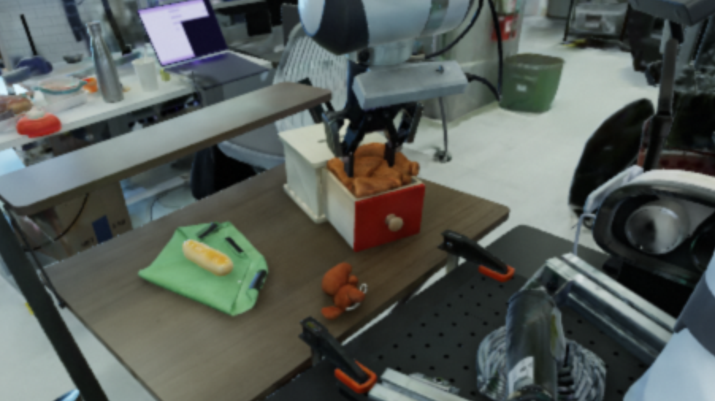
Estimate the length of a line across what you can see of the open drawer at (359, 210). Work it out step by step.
Actual size ~ 16.1 cm
Opposite edges: (321, 207), (421, 217)
Apparent size = sqrt((421 - 321)**2 + (217 - 207)**2) = 100 px
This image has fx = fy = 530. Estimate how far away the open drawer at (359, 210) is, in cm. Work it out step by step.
Distance = focal length * actual size / apparent size = 530 * 16.1 / 100 = 85.3 cm
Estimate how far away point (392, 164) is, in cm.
79.3
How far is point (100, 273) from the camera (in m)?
0.806
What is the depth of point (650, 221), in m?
0.565
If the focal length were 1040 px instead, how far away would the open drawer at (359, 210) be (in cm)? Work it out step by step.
Distance = focal length * actual size / apparent size = 1040 * 16.1 / 100 = 167.4 cm
